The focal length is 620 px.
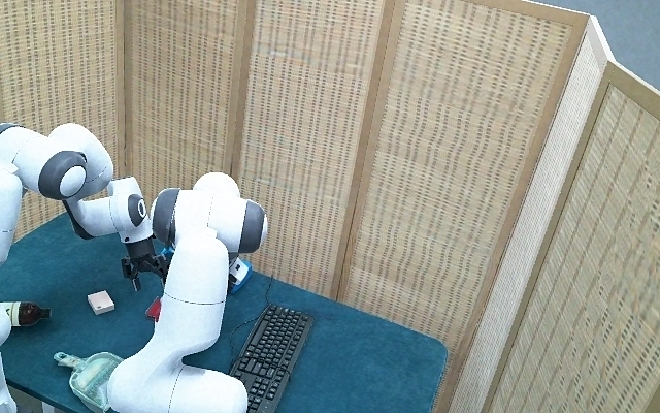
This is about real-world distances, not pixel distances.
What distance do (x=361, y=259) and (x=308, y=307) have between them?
32.5 centimetres

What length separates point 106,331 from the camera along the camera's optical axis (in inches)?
67.45

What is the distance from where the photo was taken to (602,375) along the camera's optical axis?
3.712 feet

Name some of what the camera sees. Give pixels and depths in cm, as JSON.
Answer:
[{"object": "black keyboard", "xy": [286, 347], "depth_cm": 174.8}, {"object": "small box", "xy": [100, 305], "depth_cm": 177.3}]

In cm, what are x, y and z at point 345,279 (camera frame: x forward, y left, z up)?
(223.1, -5.8, -26.3)

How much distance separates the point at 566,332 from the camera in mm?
1268

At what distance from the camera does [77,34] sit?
6.865 ft

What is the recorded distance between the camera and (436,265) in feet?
6.833

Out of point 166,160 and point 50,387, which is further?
point 166,160

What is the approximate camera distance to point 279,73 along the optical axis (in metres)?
2.001

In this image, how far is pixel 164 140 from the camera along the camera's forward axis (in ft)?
7.702

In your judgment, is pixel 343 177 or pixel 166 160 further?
pixel 166 160

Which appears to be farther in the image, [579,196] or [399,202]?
[399,202]

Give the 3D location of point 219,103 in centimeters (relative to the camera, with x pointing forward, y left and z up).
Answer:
(215.6, 38.8, 35.9)

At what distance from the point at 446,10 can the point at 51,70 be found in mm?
1314

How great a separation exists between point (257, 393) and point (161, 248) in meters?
0.713

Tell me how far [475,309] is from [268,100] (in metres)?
0.995

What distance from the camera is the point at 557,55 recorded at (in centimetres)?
166.3
